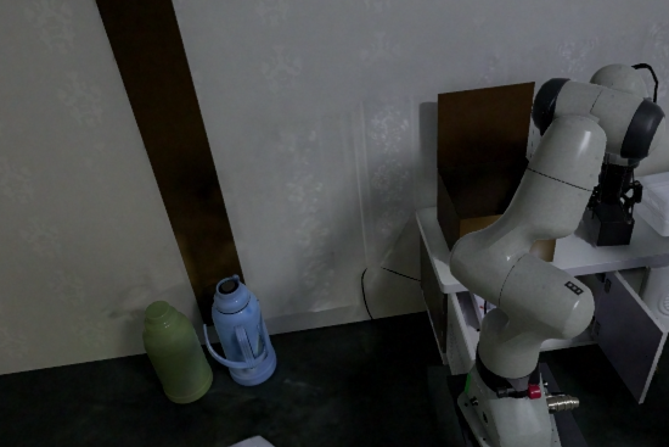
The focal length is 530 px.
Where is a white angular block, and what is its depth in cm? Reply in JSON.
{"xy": [253, 446], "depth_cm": 155.6}
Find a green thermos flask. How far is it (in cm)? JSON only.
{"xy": [190, 376], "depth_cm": 167.5}
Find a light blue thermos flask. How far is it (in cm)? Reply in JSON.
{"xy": [247, 324], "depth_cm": 162.3}
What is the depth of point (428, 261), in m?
1.654
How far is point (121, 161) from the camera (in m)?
1.505
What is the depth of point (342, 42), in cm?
139.0
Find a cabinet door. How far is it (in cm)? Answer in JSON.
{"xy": [629, 347], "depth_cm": 143.8}
